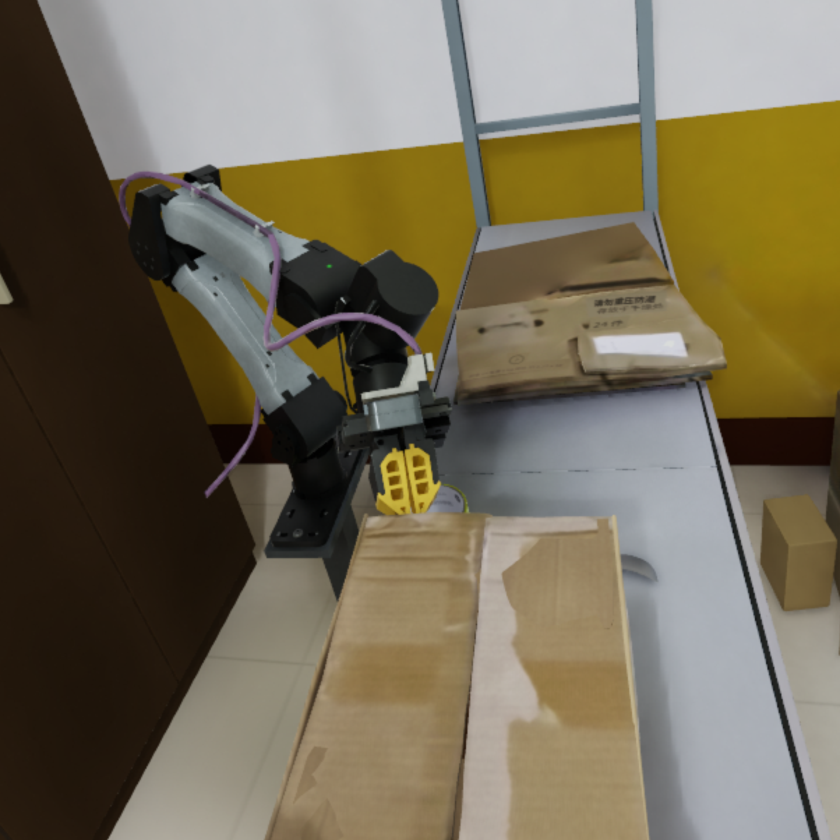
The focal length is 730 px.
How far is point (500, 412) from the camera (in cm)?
104.1
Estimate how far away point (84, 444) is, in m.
1.347
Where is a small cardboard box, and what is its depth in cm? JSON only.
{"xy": [796, 549], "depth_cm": 148.4}
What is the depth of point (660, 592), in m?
0.732
